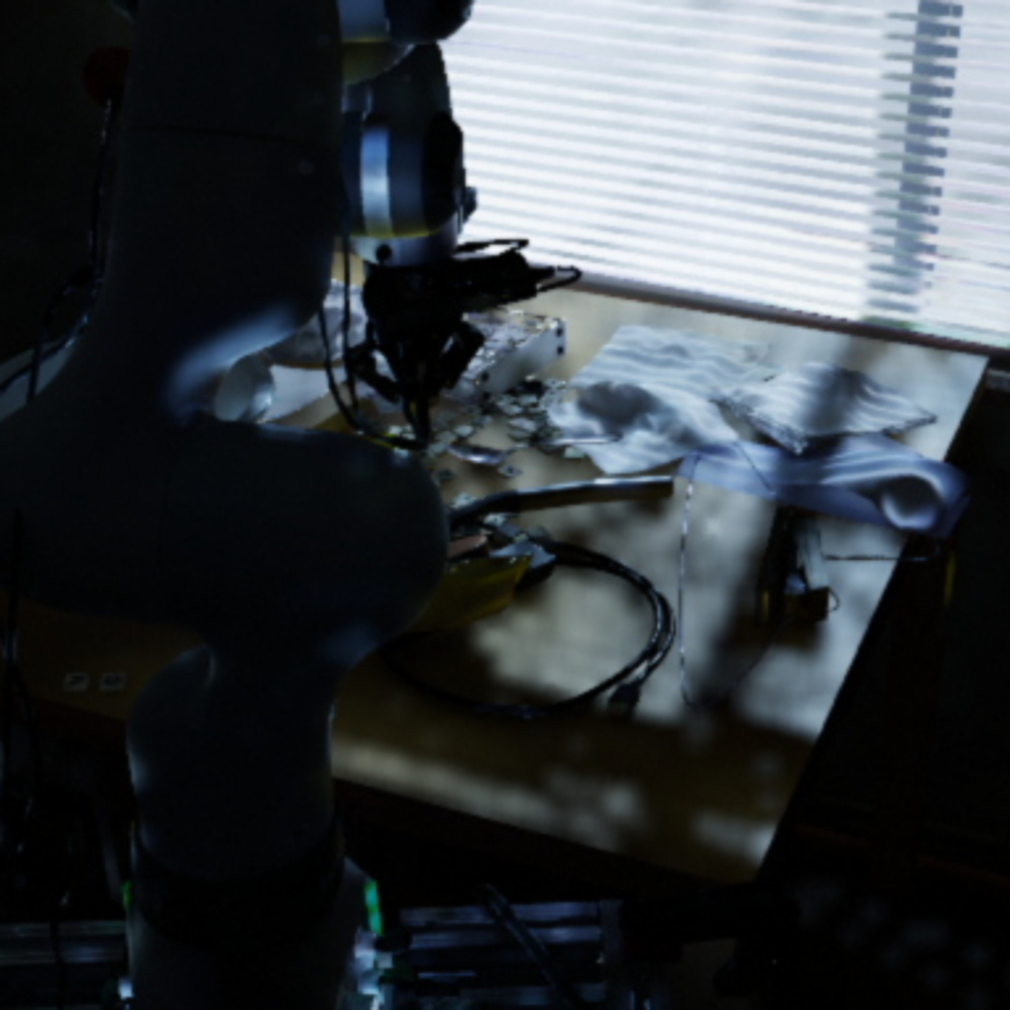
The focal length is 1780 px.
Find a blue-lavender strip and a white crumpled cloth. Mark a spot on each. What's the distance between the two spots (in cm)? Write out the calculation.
Blue-lavender strip: pixel (890, 474), depth ≈ 166.2 cm
White crumpled cloth: pixel (635, 408), depth ≈ 181.1 cm
Difference across the image ≈ 24.3 cm
Depth difference = 181.1 − 166.2 = 14.9 cm
Total distance = √(difference across the image² + depth difference²) = √(24.3² + 14.9²) = 28.5 cm
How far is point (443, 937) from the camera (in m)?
1.145
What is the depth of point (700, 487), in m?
1.711
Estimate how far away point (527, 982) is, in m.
1.156
